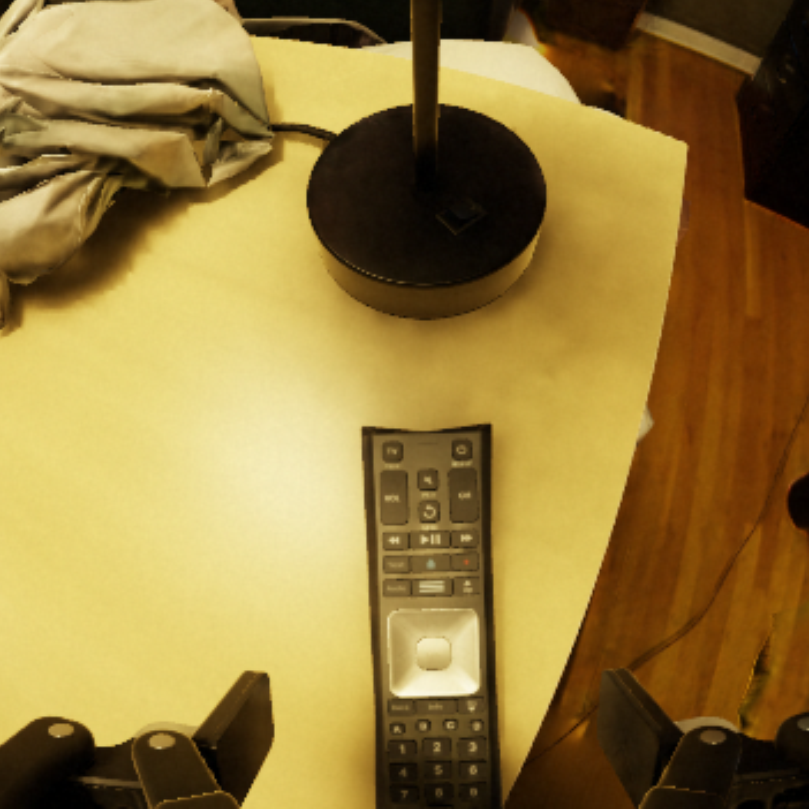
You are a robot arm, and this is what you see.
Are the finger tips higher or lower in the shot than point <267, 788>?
Higher.

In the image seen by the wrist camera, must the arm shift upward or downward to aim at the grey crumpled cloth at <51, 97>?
up

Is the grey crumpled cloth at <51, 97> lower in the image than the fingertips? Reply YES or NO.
NO.

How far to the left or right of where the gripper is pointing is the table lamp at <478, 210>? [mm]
right: 21

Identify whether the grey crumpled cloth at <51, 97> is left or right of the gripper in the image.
left

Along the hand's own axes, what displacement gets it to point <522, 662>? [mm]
right: 37, then down: 26, then forward: 76

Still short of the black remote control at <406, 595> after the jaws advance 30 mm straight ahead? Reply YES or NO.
YES.

